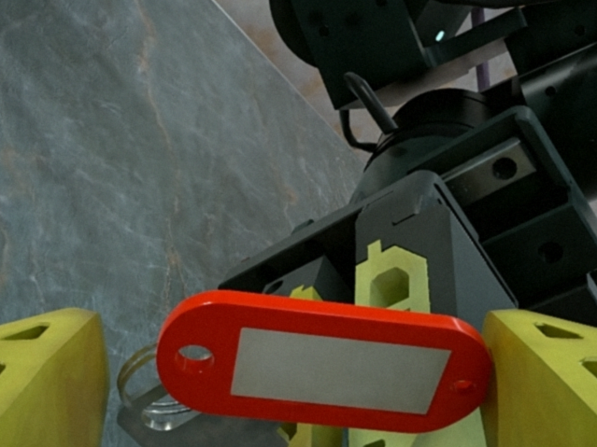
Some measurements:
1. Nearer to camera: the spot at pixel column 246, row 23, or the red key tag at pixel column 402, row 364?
The red key tag at pixel column 402, row 364
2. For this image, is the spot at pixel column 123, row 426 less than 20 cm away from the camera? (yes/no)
Yes
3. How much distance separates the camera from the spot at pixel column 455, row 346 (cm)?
9.9 cm
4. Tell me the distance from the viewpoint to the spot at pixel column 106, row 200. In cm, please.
37.6 cm
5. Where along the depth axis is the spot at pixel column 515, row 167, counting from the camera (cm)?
18.3 cm
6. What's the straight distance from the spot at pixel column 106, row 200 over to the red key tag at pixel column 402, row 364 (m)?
0.299 m
